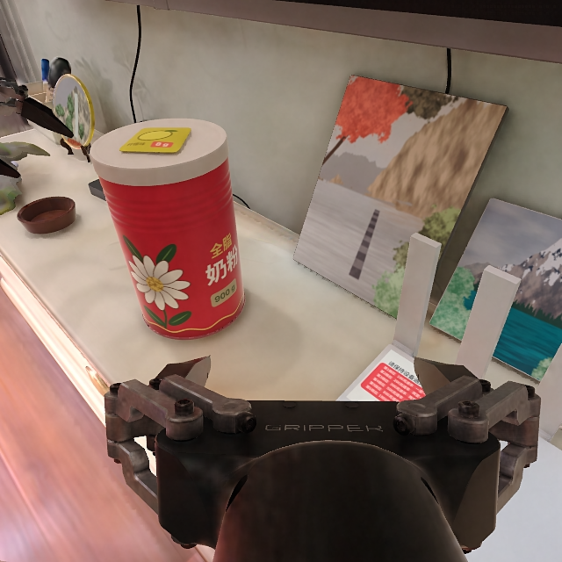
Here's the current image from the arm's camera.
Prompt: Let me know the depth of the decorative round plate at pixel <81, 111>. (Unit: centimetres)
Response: 87.5 centimetres

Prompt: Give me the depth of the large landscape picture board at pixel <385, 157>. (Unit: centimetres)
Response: 50.7 centimetres

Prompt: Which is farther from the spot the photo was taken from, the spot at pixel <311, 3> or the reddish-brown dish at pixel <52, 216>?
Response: The reddish-brown dish at pixel <52, 216>

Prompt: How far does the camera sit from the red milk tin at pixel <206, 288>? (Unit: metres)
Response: 0.467 metres

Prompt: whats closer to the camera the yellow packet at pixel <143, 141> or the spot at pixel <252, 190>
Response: The yellow packet at pixel <143, 141>

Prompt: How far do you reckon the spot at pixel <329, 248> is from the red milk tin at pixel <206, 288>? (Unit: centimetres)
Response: 18.6 centimetres

